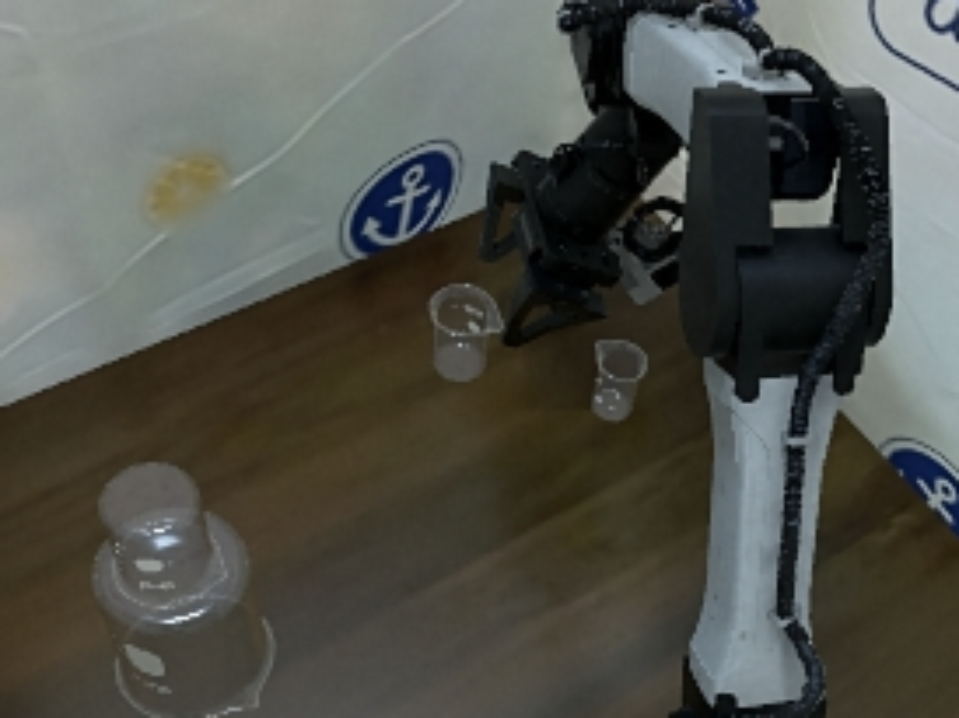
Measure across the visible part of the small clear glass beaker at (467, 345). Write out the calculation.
Physical span ≈ 7.4 cm
Endpoints: (467, 283), (467, 380)
Apparent span = 380 - 283 = 97 px
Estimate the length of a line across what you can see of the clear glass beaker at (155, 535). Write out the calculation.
Physical span ≈ 5.1 cm
Endpoints: (112, 551), (206, 518)
Apparent span = √((206 - 112)² + (551 - 518)²) = 100 px
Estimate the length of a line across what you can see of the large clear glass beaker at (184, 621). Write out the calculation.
Physical span ≈ 8.4 cm
Endpoints: (112, 641), (258, 602)
Apparent span = √((258 - 112)² + (641 - 602)²) = 151 px
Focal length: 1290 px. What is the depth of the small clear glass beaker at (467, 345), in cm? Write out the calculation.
Distance from the camera = focal length × physical span / apparent span = 1290 × 7.4 / 97 = 98.4 cm
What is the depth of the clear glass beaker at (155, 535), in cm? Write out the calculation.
Distance from the camera = focal length × physical span / apparent span = 1290 × 5.1 / 100 = 65.8 cm
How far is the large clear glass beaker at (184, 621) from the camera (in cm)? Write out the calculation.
Distance from the camera = focal length × physical span / apparent span = 1290 × 8.4 / 151 = 71.8 cm
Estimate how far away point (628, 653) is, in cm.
91.5
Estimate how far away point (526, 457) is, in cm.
98.5
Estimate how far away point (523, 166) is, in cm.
90.4
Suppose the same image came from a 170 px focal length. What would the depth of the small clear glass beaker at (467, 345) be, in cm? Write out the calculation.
Distance from the camera = focal length × physical span / apparent span = 170 × 7.4 / 97 = 13.0 cm
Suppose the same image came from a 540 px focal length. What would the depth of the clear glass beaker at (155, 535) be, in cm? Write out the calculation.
Distance from the camera = focal length × physical span / apparent span = 540 × 5.1 / 100 = 27.5 cm
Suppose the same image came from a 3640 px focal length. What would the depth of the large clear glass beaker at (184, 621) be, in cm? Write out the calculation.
Distance from the camera = focal length × physical span / apparent span = 3640 × 8.4 / 151 = 202.5 cm
